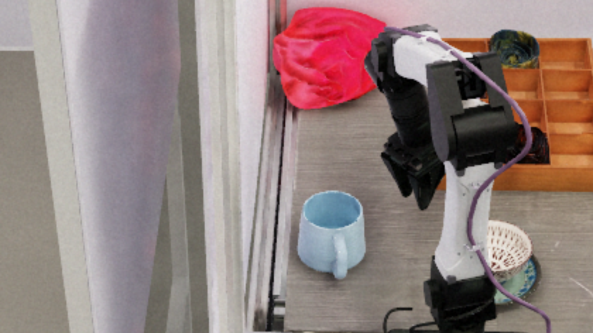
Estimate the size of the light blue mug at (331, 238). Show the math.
True size ≈ 12.7 cm
Edges: (331, 190), (331, 271)
Size in pixels = 271 - 190 = 81 px
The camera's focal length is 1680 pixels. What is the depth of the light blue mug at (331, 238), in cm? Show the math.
Distance from the camera = focal length * true size / size in pixels = 1680 * 12.7 / 81 = 263.4 cm
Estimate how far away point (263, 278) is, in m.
2.641
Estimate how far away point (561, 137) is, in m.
2.689
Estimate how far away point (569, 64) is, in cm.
287.8
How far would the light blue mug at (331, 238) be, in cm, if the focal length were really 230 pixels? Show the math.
Distance from the camera = focal length * true size / size in pixels = 230 * 12.7 / 81 = 36.1 cm
